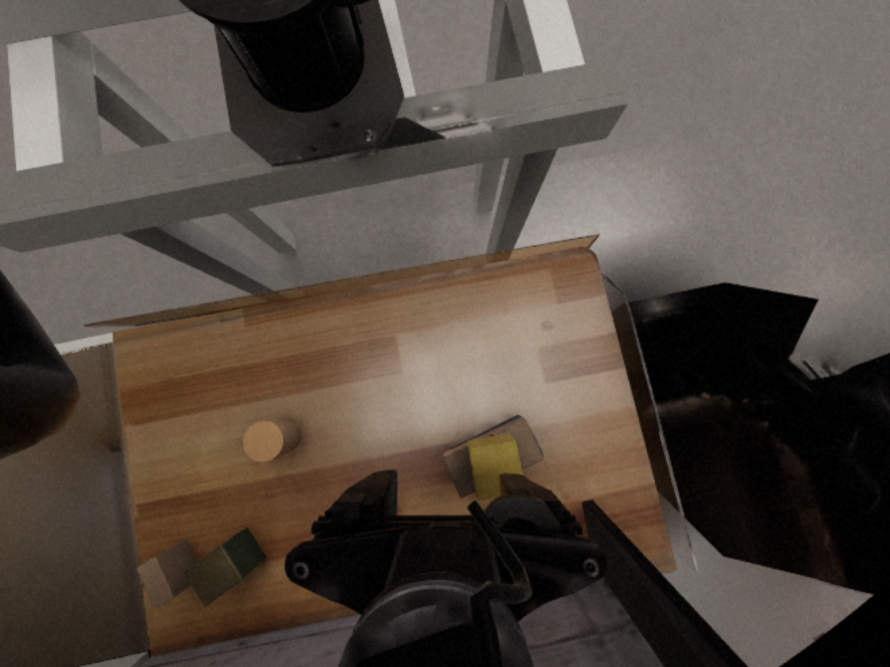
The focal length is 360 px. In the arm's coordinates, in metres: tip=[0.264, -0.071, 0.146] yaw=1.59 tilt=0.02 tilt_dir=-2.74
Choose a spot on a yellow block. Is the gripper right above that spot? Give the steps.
Yellow block: at (483, 452)
Where the gripper would land: (450, 468)
Error right in the image ~ 0.019 m
Error up in the image ~ 0.015 m
Image right, in the arm's axes = (cos(yaw), sin(yaw)) = (cos(1.59), sin(1.59)) = (-0.019, 1.000)
Image up, in the arm's axes = (-sin(yaw), cos(yaw)) = (-1.000, -0.019)
Move = error right * image right + error up * image up = 0.019 * (-0.019, 1.000) + 0.015 * (-1.000, -0.019) = (-0.015, 0.019) m
Goal = tip + move = (0.264, -0.071) + (-0.015, 0.019) = (0.249, -0.052) m
Length of the move = sqrt((-0.015)**2 + 0.019**2) = 0.024 m
Lined up (within 0.02 m)? 0.024 >= 0.02, so no
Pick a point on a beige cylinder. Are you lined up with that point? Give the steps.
Beige cylinder: at (285, 438)
Where the gripper would land: (450, 468)
Error right in the image ~ -0.116 m
Error up in the image ~ 0.015 m
Image right, in the arm's axes = (cos(yaw), sin(yaw)) = (cos(1.59), sin(1.59)) = (-0.019, 1.000)
Image up, in the arm's axes = (-sin(yaw), cos(yaw)) = (-1.000, -0.019)
Move = error right * image right + error up * image up = -0.116 * (-0.019, 1.000) + 0.015 * (-1.000, -0.019) = (-0.013, -0.116) m
Goal = tip + move = (0.264, -0.071) + (-0.013, -0.116) = (0.251, -0.187) m
Length of the move = sqrt((-0.013)**2 + (-0.116)**2) = 0.117 m
Lined up (within 0.02 m)? 0.117 >= 0.02, so no
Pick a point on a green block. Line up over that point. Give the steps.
Green block: at (235, 556)
Where the gripper would land: (450, 468)
Error right in the image ~ -0.146 m
Error up in the image ~ -0.063 m
Image right, in the arm's axes = (cos(yaw), sin(yaw)) = (cos(1.59), sin(1.59)) = (-0.019, 1.000)
Image up, in the arm's axes = (-sin(yaw), cos(yaw)) = (-1.000, -0.019)
Move = error right * image right + error up * image up = -0.146 * (-0.019, 1.000) + (-0.063) * (-1.000, -0.019) = (0.066, -0.145) m
Goal = tip + move = (0.264, -0.071) + (0.066, -0.145) = (0.330, -0.216) m
Length of the move = sqrt(0.066**2 + (-0.145)**2) = 0.159 m
Lined up before moving (within 0.02 m)? 0.159 >= 0.02, so no
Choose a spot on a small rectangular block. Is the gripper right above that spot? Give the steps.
Small rectangular block: at (160, 583)
Where the gripper would land: (450, 468)
Error right in the image ~ -0.193 m
Error up in the image ~ -0.079 m
Image right, in the arm's axes = (cos(yaw), sin(yaw)) = (cos(1.59), sin(1.59)) = (-0.019, 1.000)
Image up, in the arm's axes = (-sin(yaw), cos(yaw)) = (-1.000, -0.019)
Move = error right * image right + error up * image up = -0.193 * (-0.019, 1.000) + (-0.079) * (-1.000, -0.019) = (0.083, -0.191) m
Goal = tip + move = (0.264, -0.071) + (0.083, -0.191) = (0.347, -0.262) m
Length of the move = sqrt(0.083**2 + (-0.191)**2) = 0.208 m
Lined up (within 0.02 m)? 0.208 >= 0.02, so no
